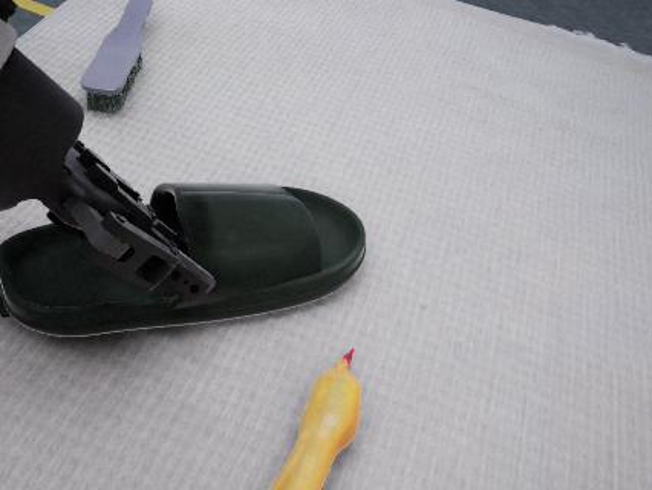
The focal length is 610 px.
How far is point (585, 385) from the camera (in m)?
0.45
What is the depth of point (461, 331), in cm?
47.1
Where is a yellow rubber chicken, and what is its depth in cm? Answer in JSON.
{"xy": [339, 386], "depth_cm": 38.4}
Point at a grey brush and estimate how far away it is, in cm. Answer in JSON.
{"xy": [124, 51], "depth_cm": 60.6}
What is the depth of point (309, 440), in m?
0.36
